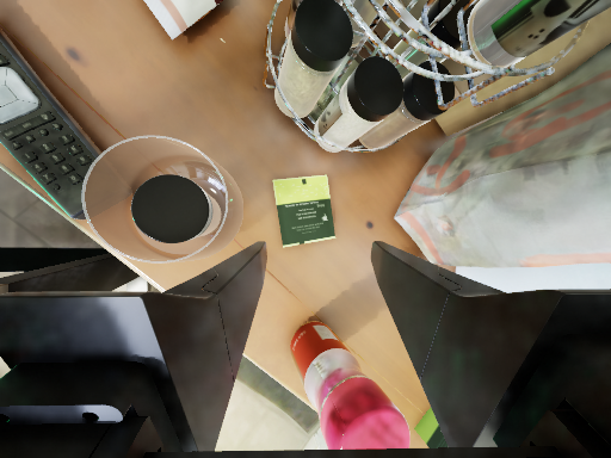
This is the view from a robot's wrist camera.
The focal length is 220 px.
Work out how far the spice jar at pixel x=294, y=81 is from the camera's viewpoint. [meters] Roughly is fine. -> 0.18 meters
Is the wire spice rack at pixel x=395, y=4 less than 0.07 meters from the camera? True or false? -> false
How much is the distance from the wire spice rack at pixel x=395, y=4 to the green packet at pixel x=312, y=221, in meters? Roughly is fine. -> 0.19 meters
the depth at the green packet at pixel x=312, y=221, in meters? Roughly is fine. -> 0.25 meters
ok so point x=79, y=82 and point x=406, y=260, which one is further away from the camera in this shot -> point x=79, y=82
